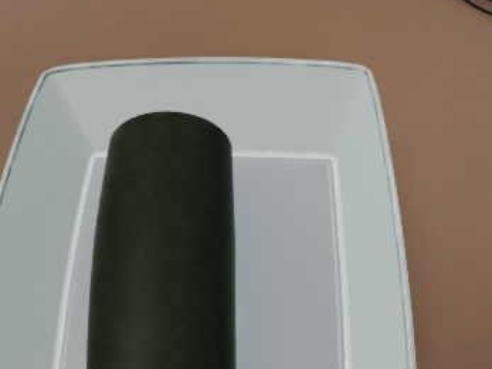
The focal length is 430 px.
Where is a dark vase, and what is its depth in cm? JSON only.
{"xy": [182, 294], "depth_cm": 22.0}
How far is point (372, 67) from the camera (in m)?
0.409
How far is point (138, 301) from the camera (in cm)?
21.4
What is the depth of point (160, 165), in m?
0.247
